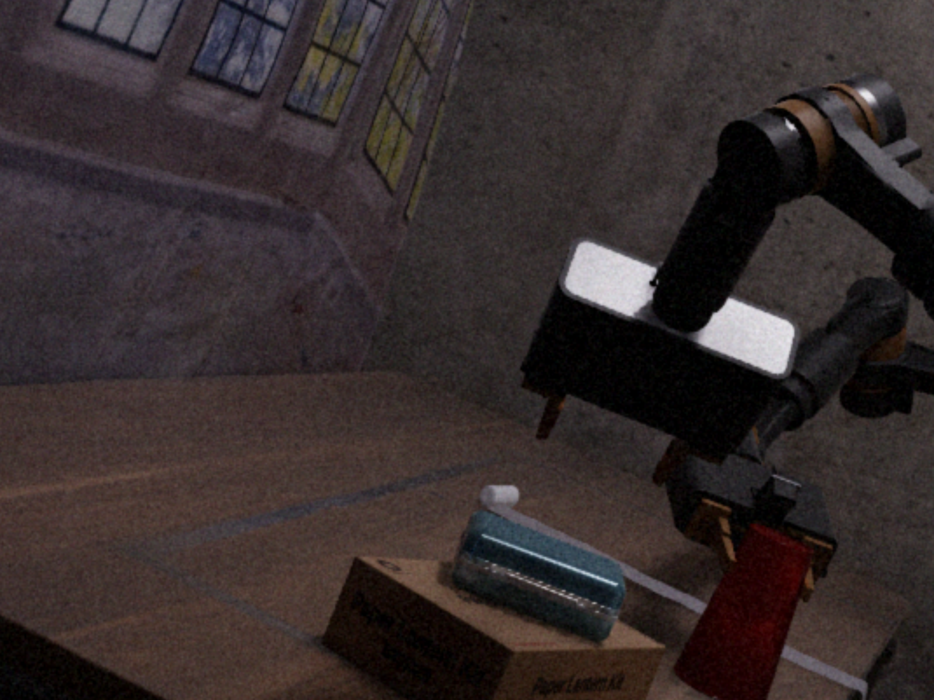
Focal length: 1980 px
What is the maximum extent of the blue case at column 501, row 578?
(A) 42 cm (B) 12 cm (C) 27 cm (D) 18 cm
(B)
The red cup at column 735, row 634 — how wide is it in reality?
(A) 11 cm (B) 7 cm (C) 17 cm (D) 4 cm
(B)
What's the biggest dimension of the red cup at column 735, row 634?
(A) 15 cm (B) 9 cm
(A)
what is distance between the blue case at column 501, row 578 and the brown cardboard package at column 512, row 690
(A) 4 cm (B) 9 cm (C) 6 cm
(B)
I'd like the distance from the camera to the brown cardboard package at column 512, row 690.
(A) 58 cm (B) 127 cm
(B)
